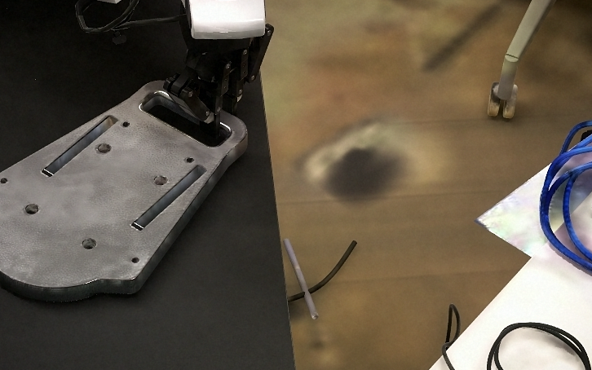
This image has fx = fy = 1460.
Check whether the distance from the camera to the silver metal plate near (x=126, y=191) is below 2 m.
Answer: yes
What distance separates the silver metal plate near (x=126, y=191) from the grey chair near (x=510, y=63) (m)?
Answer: approximately 1.31 m
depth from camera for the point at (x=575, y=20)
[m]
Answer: approximately 2.87 m
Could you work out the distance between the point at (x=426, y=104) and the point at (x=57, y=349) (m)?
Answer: approximately 1.51 m
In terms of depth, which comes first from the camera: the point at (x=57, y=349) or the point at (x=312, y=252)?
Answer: the point at (x=57, y=349)
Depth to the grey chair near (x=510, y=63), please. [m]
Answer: approximately 2.54 m
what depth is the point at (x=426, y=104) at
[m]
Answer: approximately 2.67 m
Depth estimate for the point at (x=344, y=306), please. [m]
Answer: approximately 2.31 m
